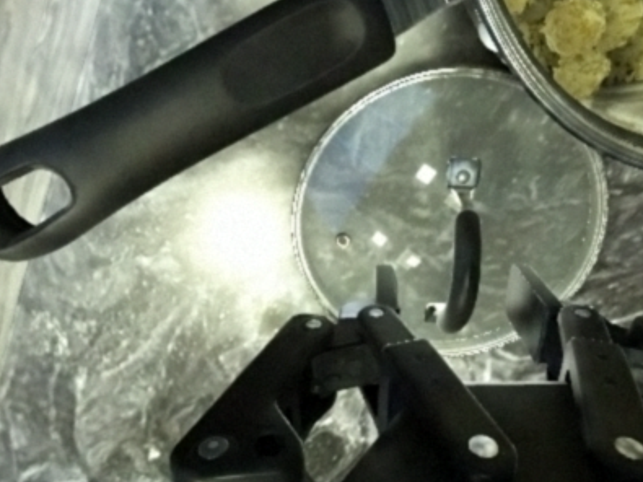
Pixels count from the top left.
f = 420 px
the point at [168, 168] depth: 4.4 in
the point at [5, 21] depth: 43.3 in
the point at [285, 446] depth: 3.1 in
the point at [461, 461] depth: 2.6 in
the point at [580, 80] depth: 6.6 in
